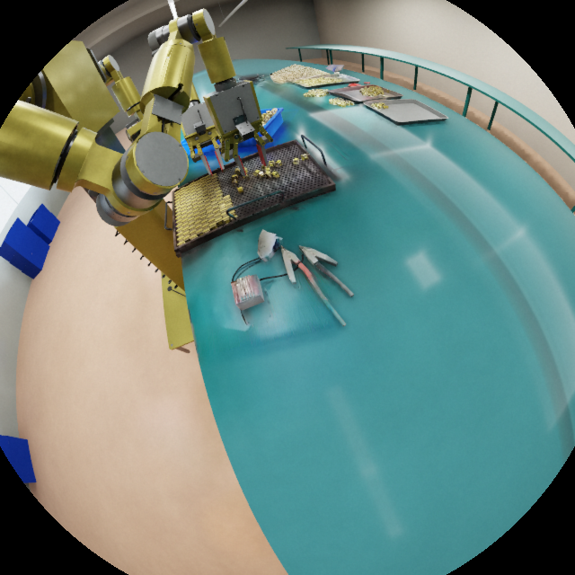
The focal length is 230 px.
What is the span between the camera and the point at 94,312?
144.1 centimetres

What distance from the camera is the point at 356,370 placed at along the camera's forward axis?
317mm

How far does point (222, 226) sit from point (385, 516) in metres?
0.629

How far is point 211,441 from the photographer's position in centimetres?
91.8

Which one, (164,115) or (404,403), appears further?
(404,403)

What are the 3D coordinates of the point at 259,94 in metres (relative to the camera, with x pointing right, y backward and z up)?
(-0.174, -1.029, 1.183)

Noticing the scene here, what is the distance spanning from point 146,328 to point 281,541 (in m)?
1.423

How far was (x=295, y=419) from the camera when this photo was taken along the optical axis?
0.298 m

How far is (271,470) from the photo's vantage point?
26.4 centimetres

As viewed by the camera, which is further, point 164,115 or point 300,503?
point 300,503

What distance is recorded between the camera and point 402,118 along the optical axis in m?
0.661

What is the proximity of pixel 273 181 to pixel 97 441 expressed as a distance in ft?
6.413

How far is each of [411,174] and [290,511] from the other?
770 millimetres

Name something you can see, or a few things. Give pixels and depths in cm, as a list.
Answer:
- black perforated tray [258, 195]: 51.9 cm
- grey metal tray [402, 109]: 71.1 cm
- ridged box [245, 296]: 36.6 cm

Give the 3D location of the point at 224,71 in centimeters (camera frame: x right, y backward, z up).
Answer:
(-10.9, -25.1, 37.1)

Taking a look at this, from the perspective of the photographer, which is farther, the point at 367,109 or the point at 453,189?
the point at 367,109

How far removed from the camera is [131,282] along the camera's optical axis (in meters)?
1.487

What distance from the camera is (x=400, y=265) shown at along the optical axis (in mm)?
381
